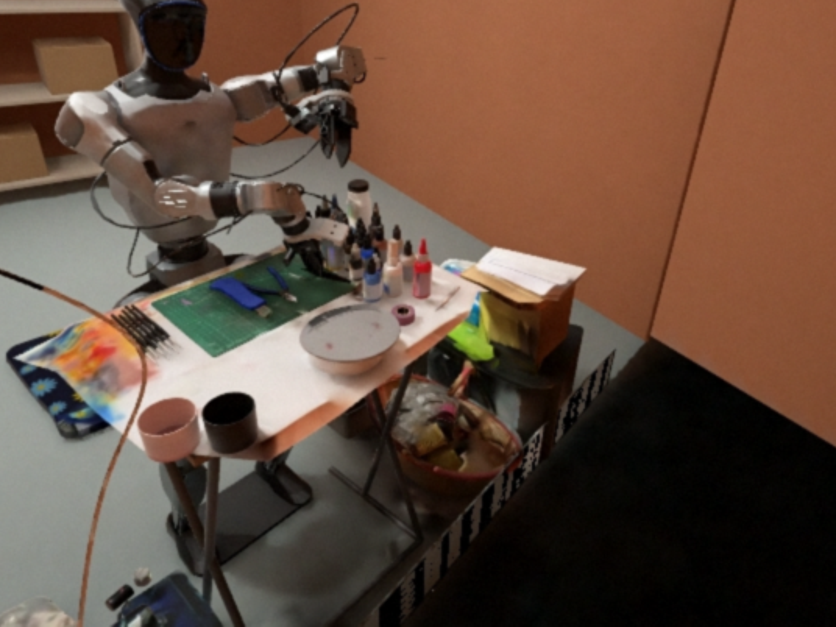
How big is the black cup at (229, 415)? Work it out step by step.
True size ≈ 8.4 cm
Opposite edges: (224, 393), (239, 452)
Size in pixels = √((239 - 224)² + (452 - 393)²) = 61 px
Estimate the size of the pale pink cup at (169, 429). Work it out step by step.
True size ≈ 8.6 cm
Opposite edges: (162, 399), (177, 459)
Size in pixels = √((177 - 162)² + (459 - 399)²) = 62 px
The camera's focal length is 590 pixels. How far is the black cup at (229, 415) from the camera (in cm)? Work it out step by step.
Depth = focal length × true size / size in pixels = 590 × 8.4 / 61 = 81.2 cm
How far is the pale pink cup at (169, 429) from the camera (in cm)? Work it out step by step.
Depth = focal length × true size / size in pixels = 590 × 8.6 / 62 = 81.8 cm
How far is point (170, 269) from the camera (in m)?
1.19
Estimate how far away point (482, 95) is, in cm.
269.9
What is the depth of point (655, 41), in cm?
197.5
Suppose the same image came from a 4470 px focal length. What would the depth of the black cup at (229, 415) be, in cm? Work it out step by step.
Depth = focal length × true size / size in pixels = 4470 × 8.4 / 61 = 615.5 cm
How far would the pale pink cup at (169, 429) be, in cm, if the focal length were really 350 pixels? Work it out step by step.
Depth = focal length × true size / size in pixels = 350 × 8.6 / 62 = 48.5 cm
